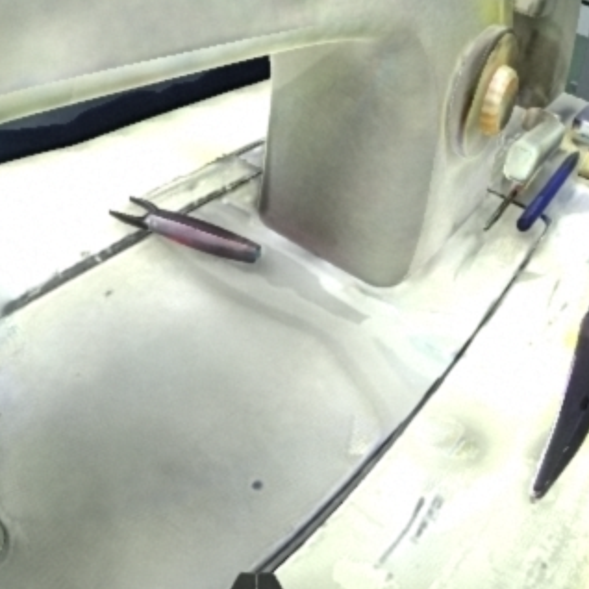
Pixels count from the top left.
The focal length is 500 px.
Q1. Depth estimate for the white sewing machine lever at (x=549, y=141), please.
A1. 234 millimeters

Q2. Checking: how far is the thread snips at (x=206, y=238) from the white sewing machine lever at (x=549, y=141)?
A2. 194 millimeters

Q3. Please report the distance between the lens and the spot at (x=565, y=497).
A3. 179 millimeters

Q4. depth of the spot at (x=523, y=478) relative to the spot at (x=45, y=36), how much more
A4. 114 millimeters

Q5. Estimate depth: the thread snips at (x=206, y=238).
A5. 271 millimeters

Q6. The spot at (x=47, y=493) and the spot at (x=486, y=213): which one is nearer to the camera?
A6. the spot at (x=47, y=493)

